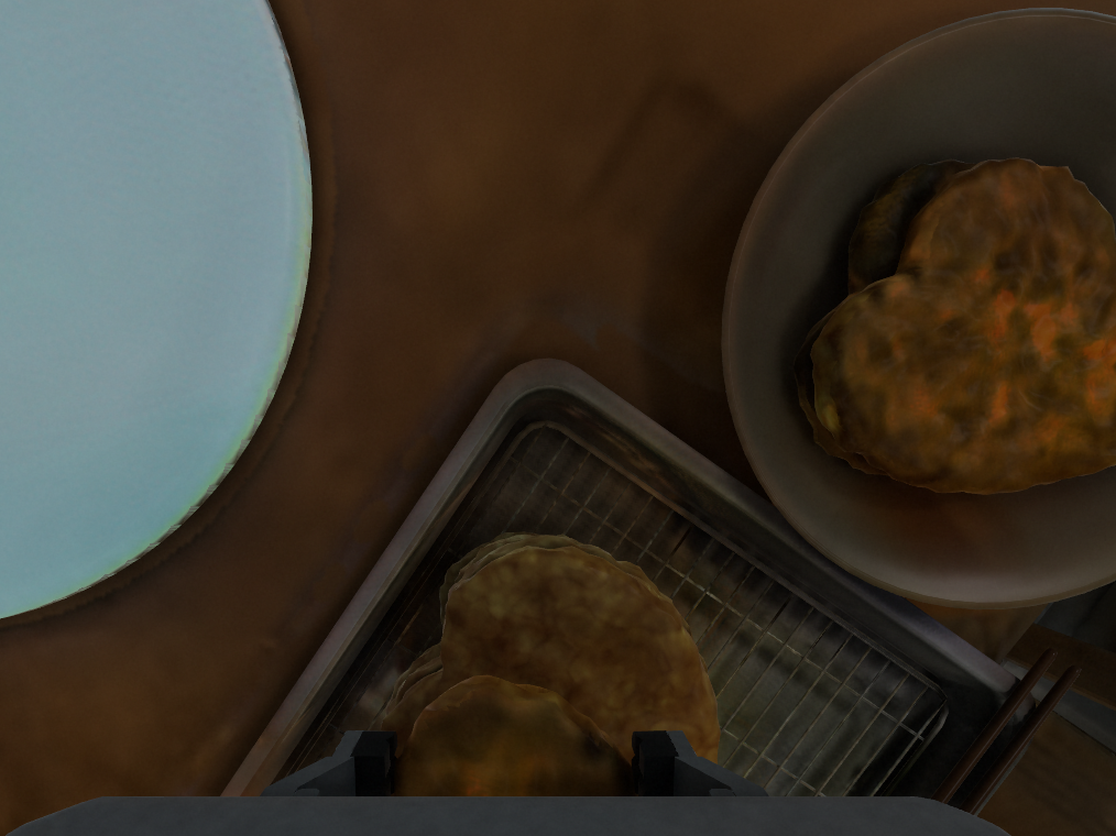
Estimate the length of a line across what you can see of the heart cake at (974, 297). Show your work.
Real size ≈ 12.0 cm
Opposite edges: (972, 167), (978, 493)
Apparent size = √((978 - 972)² + (493 - 167)²) = 326 px
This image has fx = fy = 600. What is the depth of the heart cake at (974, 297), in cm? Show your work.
Depth = focal length × real size / apparent size = 600 × 12.0 / 326 = 22.1 cm
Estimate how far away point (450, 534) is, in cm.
27.8
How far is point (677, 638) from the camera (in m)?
0.222
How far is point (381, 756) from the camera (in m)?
0.164
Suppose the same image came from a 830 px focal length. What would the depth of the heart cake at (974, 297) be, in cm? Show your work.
Depth = focal length × real size / apparent size = 830 × 12.0 / 326 = 30.6 cm
